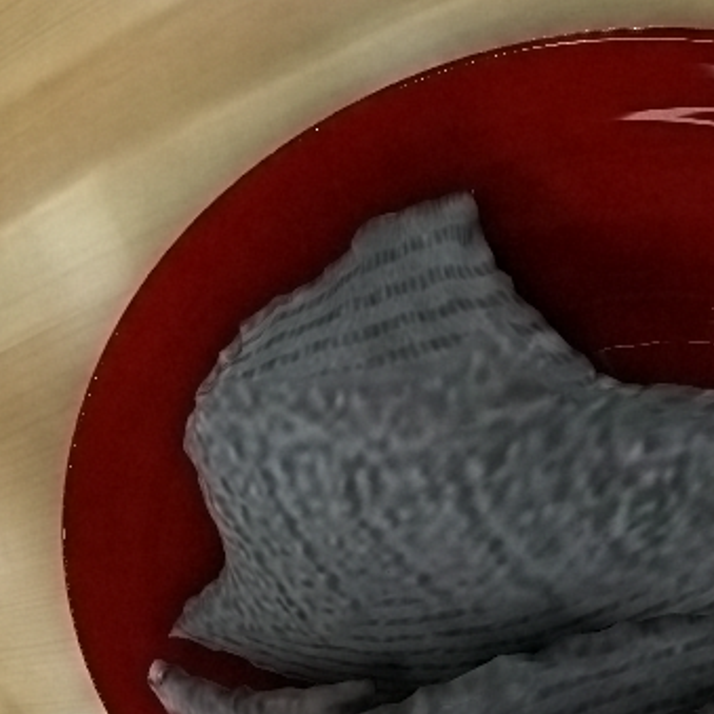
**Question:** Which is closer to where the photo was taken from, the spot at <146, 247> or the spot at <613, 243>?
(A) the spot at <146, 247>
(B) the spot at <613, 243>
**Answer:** (B)

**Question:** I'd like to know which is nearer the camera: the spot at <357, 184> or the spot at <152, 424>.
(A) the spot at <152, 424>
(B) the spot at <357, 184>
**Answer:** (B)

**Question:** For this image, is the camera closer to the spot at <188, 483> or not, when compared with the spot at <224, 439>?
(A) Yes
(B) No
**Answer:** (B)

